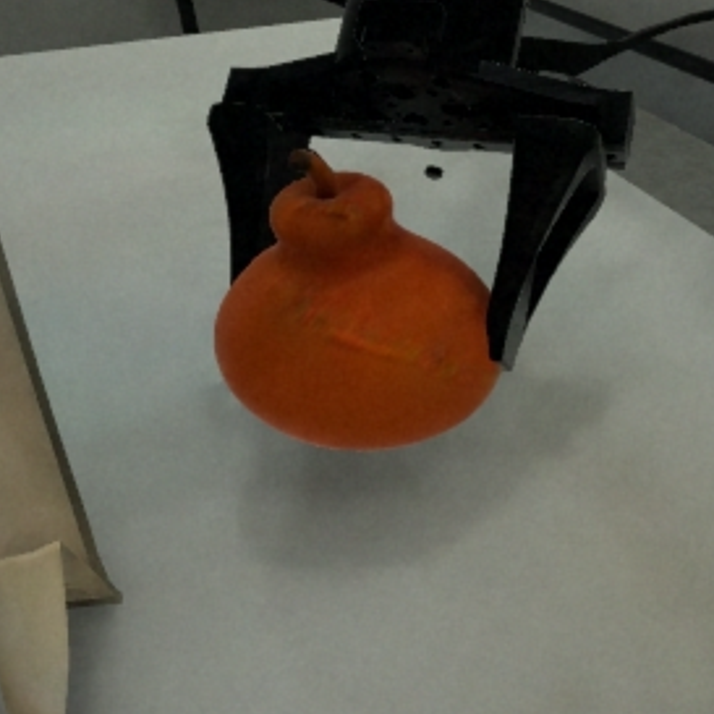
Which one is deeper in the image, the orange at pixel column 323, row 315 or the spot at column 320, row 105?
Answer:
My answer is the spot at column 320, row 105.
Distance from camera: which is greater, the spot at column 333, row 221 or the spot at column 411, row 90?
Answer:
The spot at column 411, row 90 sits farther back.
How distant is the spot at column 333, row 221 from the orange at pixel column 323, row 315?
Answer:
Around 2.6 centimetres, point to point.
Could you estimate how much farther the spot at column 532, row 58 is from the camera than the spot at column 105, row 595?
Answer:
Just about 10.8 centimetres.
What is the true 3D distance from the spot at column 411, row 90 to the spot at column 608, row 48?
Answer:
I'd say 19.7 centimetres.
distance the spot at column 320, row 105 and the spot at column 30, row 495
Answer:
approx 15.6 centimetres
